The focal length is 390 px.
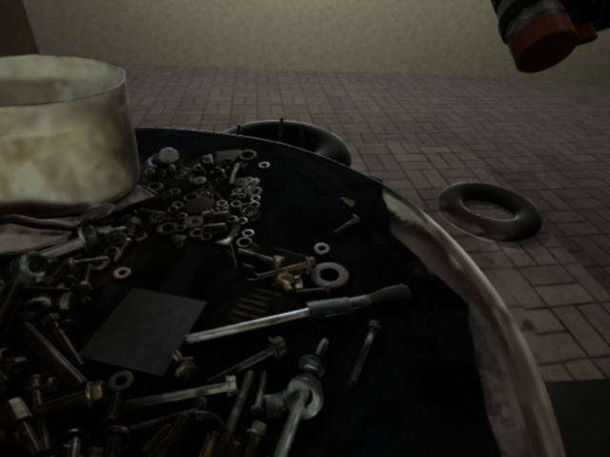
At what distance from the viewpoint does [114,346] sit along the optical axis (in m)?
0.239

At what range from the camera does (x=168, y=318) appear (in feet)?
0.846

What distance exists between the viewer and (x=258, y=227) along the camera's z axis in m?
0.344

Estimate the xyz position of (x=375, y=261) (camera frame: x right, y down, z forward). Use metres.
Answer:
(0.055, 0.026, 0.311)

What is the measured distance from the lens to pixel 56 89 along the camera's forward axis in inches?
15.34

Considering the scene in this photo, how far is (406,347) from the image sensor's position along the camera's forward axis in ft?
0.803

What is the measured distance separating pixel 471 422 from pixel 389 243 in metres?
0.150

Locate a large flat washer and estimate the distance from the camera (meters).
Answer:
(316, 270), 0.301 meters

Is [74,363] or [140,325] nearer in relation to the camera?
[74,363]

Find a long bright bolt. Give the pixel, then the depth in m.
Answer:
(233,386), 0.212 m

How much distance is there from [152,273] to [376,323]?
0.169 m

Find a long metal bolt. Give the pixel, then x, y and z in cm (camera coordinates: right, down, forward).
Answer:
[302, 382], at (-0.1, 8.2, 20.9)

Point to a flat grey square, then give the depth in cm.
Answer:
(150, 317), 25.8 cm

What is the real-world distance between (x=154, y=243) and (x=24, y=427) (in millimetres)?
160

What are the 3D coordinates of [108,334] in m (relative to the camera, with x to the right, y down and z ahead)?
(-0.123, 0.066, 0.246)

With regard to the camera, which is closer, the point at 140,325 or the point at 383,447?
the point at 383,447

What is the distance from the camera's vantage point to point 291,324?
0.853 ft

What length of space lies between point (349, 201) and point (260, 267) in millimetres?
112

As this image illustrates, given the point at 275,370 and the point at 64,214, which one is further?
the point at 64,214

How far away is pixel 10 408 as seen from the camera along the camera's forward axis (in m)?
0.195

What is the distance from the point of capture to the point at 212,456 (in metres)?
0.185
